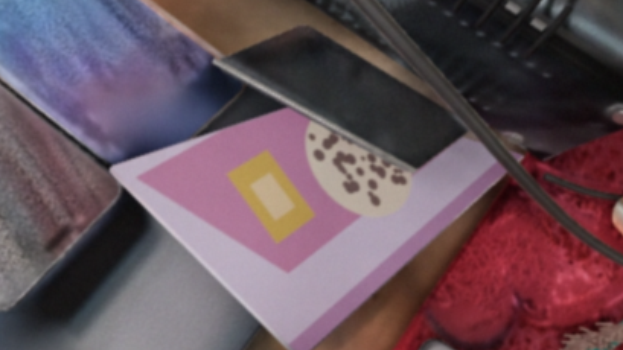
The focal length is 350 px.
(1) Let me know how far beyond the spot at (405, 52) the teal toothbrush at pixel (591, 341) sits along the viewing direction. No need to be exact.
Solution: 2 inches
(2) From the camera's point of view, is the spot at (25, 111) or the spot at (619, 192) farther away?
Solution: the spot at (619, 192)
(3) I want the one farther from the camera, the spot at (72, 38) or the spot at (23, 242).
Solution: the spot at (72, 38)
